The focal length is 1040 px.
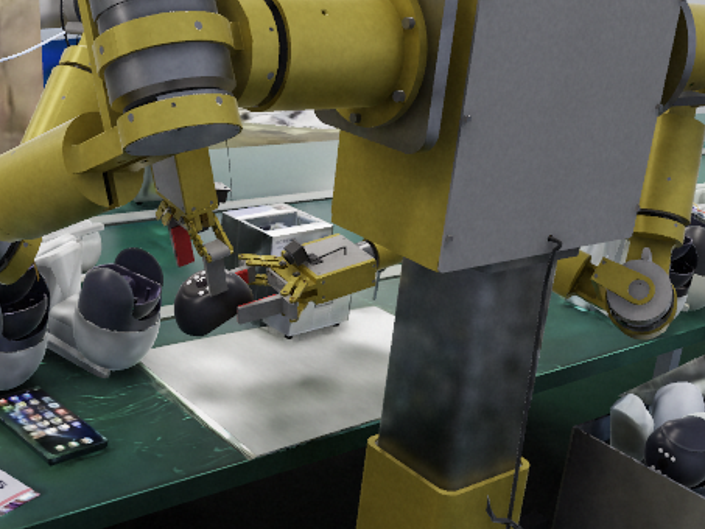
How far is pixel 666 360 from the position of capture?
8.728 ft

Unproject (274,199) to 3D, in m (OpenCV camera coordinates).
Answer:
(-0.170, -0.141, 2.266)

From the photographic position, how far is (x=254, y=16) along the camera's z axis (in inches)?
31.53

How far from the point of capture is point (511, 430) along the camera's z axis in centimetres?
115.9

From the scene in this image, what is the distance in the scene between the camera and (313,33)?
32.55 inches

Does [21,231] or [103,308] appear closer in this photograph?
[21,231]

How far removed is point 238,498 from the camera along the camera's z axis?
8.239ft

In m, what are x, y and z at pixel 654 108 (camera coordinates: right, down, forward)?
(0.315, -0.164, 1.097)

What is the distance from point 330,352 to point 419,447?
417 mm

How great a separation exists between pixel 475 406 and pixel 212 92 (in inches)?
19.48

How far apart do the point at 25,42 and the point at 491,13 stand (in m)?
2.00

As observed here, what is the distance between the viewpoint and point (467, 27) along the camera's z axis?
35.31 inches

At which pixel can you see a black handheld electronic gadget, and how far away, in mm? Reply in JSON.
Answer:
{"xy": [50, 422], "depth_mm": 1236}

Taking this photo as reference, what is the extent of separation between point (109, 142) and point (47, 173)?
7.2cm

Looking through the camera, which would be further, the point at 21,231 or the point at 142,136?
the point at 21,231

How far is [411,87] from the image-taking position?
0.89 m

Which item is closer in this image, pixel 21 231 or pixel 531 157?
pixel 21 231

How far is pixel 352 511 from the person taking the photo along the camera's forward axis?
251.8cm
